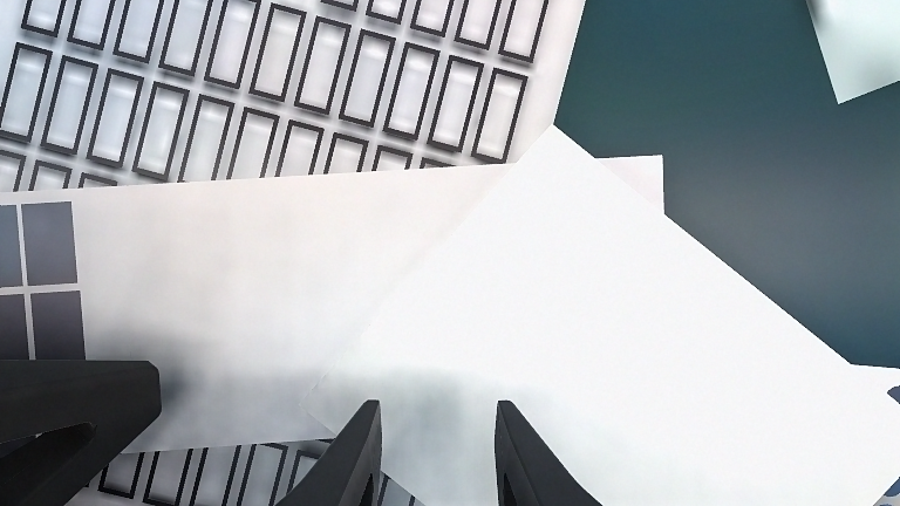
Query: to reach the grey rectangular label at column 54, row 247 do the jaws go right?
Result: No.
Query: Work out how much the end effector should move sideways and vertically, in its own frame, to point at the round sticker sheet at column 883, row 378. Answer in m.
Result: 0.136 m right and 0.016 m down.
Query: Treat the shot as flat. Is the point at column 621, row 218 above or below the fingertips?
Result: Above.
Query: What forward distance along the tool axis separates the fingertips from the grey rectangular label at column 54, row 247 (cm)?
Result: Roughly 4.4 cm.
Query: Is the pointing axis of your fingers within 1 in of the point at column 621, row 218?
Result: No.
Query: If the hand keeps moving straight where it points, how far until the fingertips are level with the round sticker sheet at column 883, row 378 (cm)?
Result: Roughly 2.9 cm.
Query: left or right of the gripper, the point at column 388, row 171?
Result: Left.
